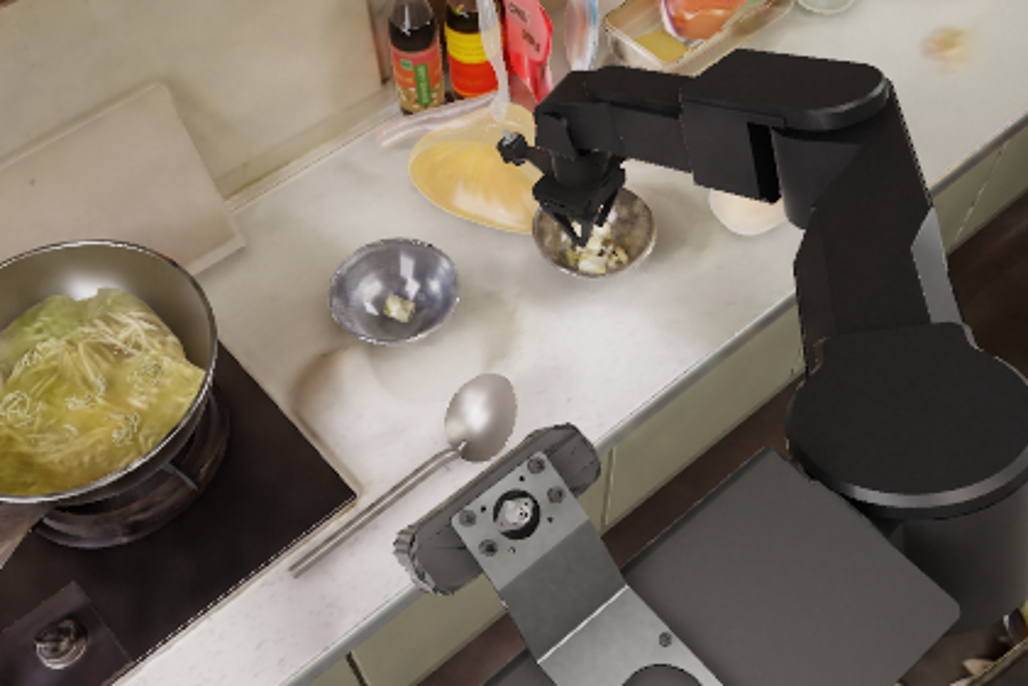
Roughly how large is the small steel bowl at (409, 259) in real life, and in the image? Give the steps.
Real span ≈ 14.1 cm
Opposite edges: (352, 334), (436, 249)
Span in pixels = √((436 - 352)² + (334 - 249)²) = 120 px
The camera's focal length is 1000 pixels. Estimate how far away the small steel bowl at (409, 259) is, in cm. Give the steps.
Depth = focal length × real span / span in pixels = 1000 × 14.1 / 120 = 117.5 cm
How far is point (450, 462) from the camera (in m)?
1.070
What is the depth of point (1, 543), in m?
0.840
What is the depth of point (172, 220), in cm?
118.8
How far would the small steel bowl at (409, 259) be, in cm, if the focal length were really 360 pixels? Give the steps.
Depth = focal length × real span / span in pixels = 360 × 14.1 / 120 = 42.3 cm
